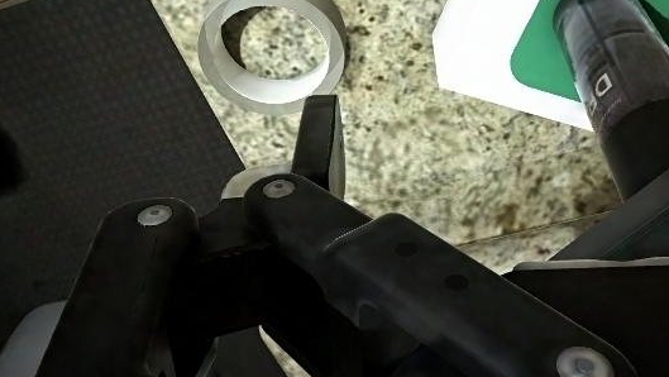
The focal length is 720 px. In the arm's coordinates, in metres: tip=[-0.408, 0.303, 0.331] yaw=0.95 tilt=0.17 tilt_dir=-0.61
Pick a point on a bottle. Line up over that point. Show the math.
Bottle: pixel (596, 55)
Where the gripper would land: above the picture
Gap right in the picture: about 0.072 m
Gap up in the picture: about -0.094 m
Picture right, in the arm's axes = (cos(yaw), sin(yaw)) = (cos(0.95), sin(0.95)) = (0.582, 0.813)
Picture up, in the arm's axes = (-sin(yaw), cos(yaw)) = (-0.813, 0.582)
Move = gap right * picture right + gap up * picture up = 0.072 * (0.582, 0.813) + (-0.094) * (-0.813, 0.582) = (0.118, 0.004) m
Target = tip + move = (-0.408, 0.303) + (0.118, 0.004) = (-0.290, 0.307) m
Length of the move = sqrt(0.118^2 + 0.004^2) = 0.118 m
Already lined up (within 0.02 m)? 0.118 >= 0.02, so no
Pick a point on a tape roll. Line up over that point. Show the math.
Tape roll: pixel (286, 91)
Where the gripper would land: above the picture
Gap right in the picture: about -0.108 m
Gap up in the picture: about -0.191 m
Picture right, in the arm's axes = (cos(yaw), sin(yaw)) = (cos(0.95), sin(0.95)) = (0.582, 0.813)
Picture up, in the arm's axes = (-sin(yaw), cos(yaw)) = (-0.813, 0.582)
Move = gap right * picture right + gap up * picture up = -0.108 * (0.582, 0.813) + (-0.191) * (-0.813, 0.582) = (0.092, -0.199) m
Target = tip + move = (-0.408, 0.303) + (0.092, -0.199) = (-0.316, 0.104) m
Length of the move = sqrt(0.092^2 + (-0.199)^2) = 0.219 m
Already lined up (within 0.02 m)? 0.219 >= 0.02, so no
